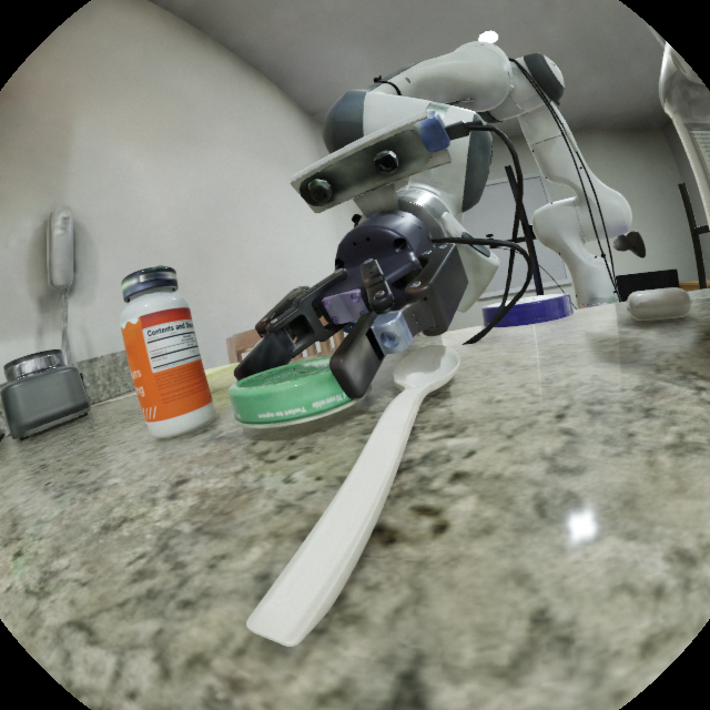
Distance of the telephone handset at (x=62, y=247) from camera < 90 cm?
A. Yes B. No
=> A.
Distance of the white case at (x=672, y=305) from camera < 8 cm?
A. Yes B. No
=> B.
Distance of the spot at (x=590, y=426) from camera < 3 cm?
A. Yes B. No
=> B.
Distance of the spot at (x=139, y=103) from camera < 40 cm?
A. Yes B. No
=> B.
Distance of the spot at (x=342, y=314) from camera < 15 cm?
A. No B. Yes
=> A.
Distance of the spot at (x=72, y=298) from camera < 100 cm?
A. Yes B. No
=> A.
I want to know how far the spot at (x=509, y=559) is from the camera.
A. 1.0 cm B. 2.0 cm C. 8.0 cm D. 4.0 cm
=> D.
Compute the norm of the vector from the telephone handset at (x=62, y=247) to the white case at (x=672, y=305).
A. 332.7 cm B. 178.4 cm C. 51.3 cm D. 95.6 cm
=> D.
